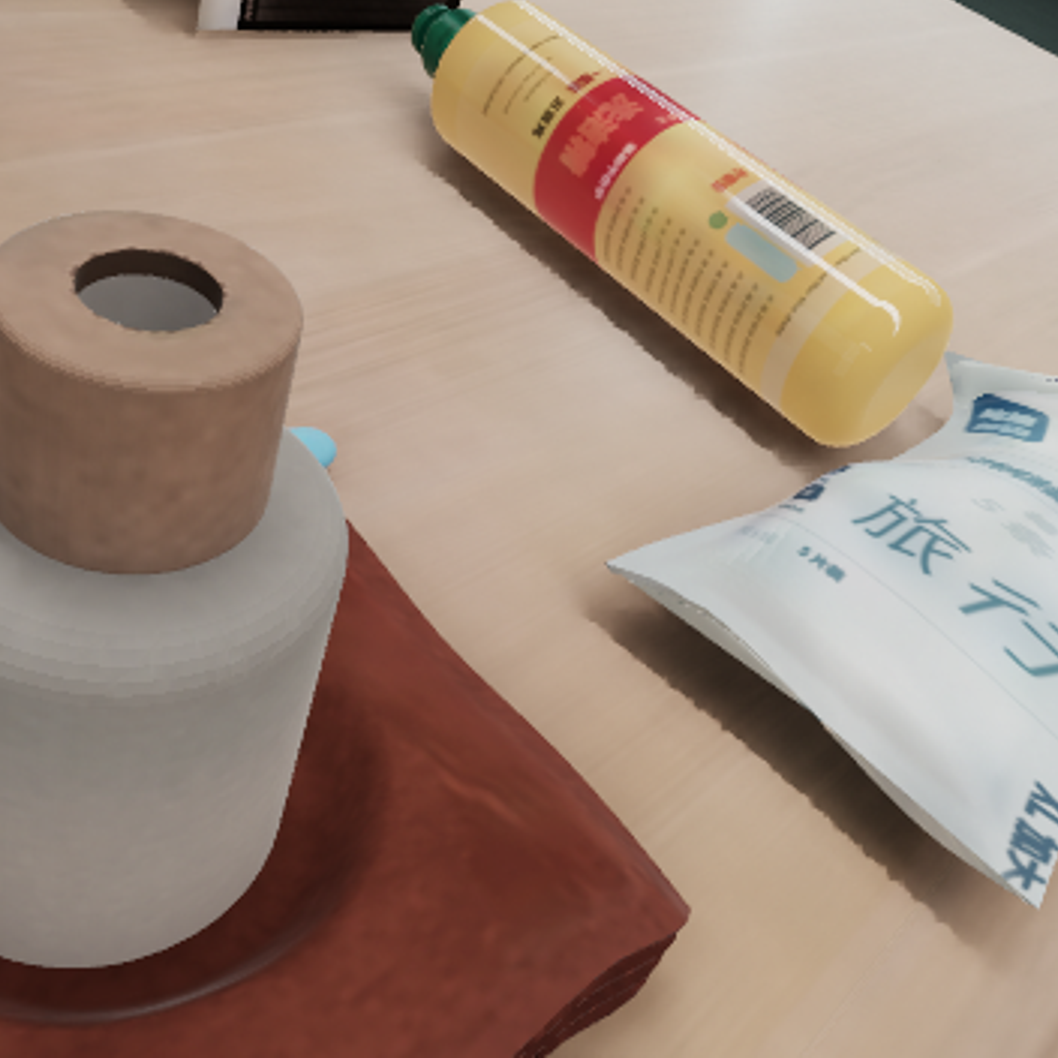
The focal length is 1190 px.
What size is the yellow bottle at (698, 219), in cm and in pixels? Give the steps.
Physical size: about 20.0 cm
Opposite edges: (461, 30), (916, 394)
Size in pixels = sqrt((916 - 461)^2 + (394 - 30)^2) = 583 px
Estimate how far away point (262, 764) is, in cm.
17.7
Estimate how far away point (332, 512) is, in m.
0.175
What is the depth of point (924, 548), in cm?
28.8
